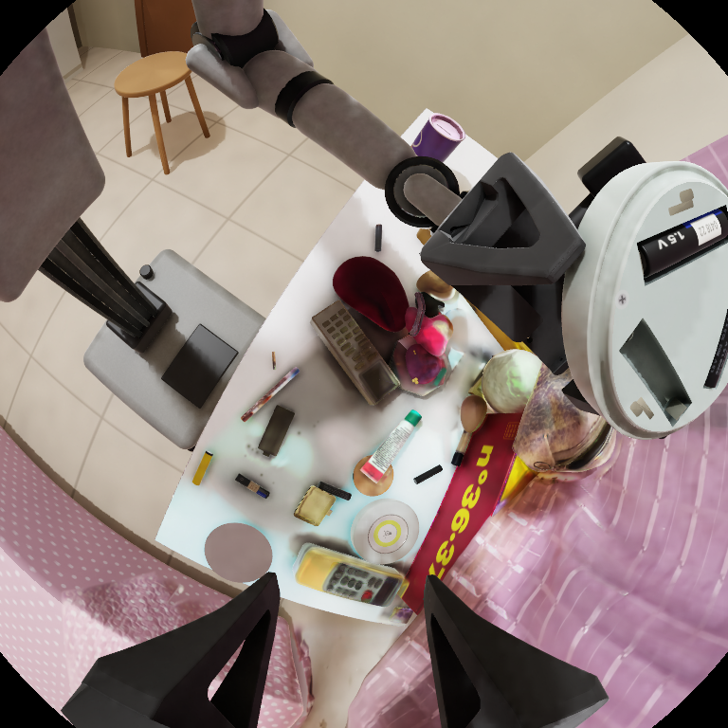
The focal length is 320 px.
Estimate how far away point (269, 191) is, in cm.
117.9
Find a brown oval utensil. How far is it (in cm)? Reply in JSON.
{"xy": [474, 412], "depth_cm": 42.0}
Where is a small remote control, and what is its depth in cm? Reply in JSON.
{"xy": [370, 369], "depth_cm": 39.6}
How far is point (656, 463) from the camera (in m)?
0.209
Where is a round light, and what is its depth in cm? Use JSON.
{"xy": [380, 531], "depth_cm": 36.4}
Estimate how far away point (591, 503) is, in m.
0.264
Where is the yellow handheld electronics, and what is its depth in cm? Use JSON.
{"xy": [367, 579], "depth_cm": 34.1}
